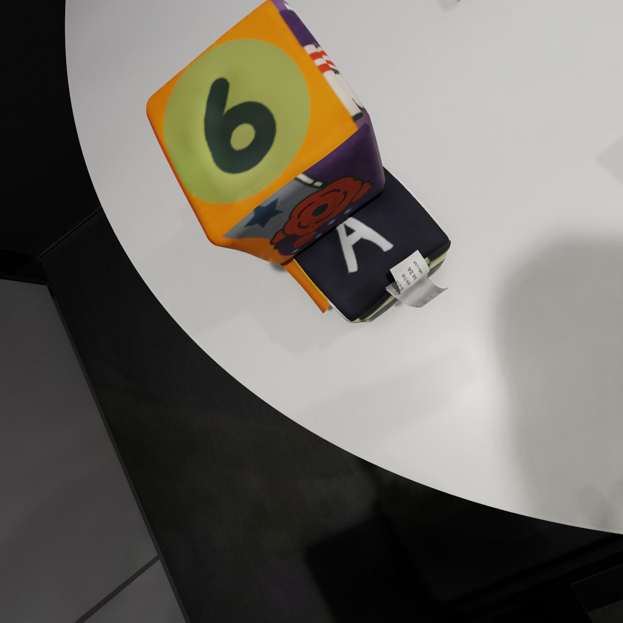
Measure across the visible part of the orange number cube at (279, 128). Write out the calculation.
Real size ≈ 7.9 cm
Endpoints: (186, 198), (345, 79)
Apparent size = √((345 − 186)² + (198 − 79)²) = 199 px
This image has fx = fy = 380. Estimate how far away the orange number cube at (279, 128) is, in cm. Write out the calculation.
Depth = focal length × real size / apparent size = 380 × 7.9 / 199 = 15.1 cm
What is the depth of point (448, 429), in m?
0.271
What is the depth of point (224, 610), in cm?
107.0
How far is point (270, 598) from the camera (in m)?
1.036
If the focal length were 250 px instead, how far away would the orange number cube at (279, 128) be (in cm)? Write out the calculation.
Depth = focal length × real size / apparent size = 250 × 7.9 / 199 = 9.9 cm
